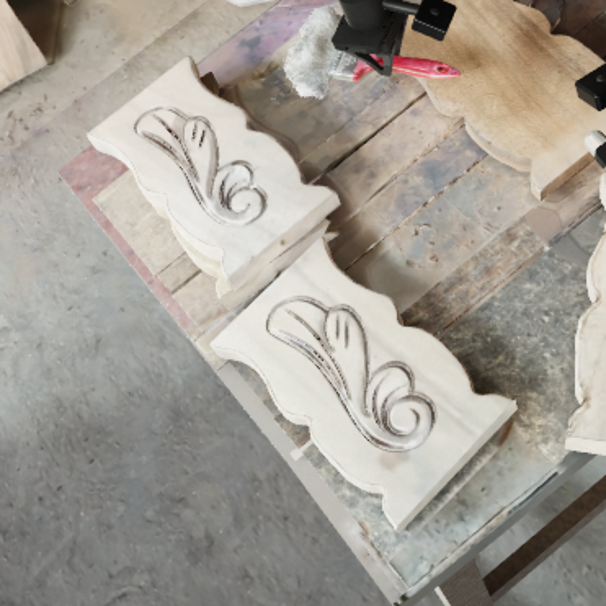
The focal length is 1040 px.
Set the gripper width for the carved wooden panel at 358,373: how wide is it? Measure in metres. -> 0.17 m
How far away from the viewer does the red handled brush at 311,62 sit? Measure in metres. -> 1.36 m
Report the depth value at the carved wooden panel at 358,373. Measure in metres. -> 1.21 m
